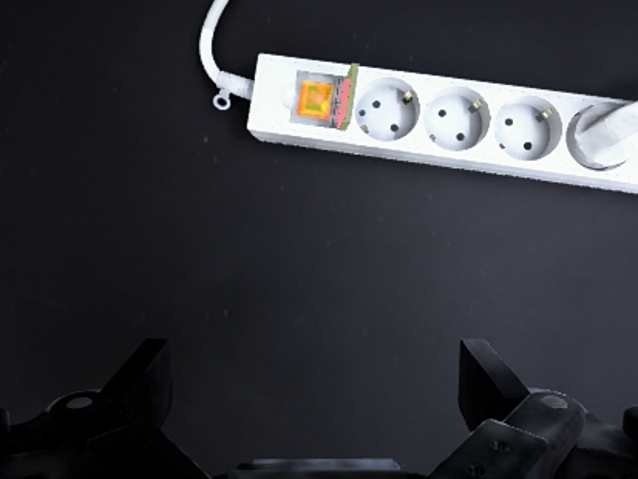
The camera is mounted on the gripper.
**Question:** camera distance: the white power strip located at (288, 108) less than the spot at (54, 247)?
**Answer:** yes

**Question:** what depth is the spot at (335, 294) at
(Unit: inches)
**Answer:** 13.9in from the camera.

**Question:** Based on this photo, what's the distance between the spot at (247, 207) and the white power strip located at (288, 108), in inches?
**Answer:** Close to 3.1in.

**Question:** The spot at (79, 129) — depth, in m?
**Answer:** Its depth is about 0.366m.

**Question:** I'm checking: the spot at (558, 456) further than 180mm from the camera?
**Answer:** no

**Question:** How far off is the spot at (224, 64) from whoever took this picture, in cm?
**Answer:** It's 35.9cm away.

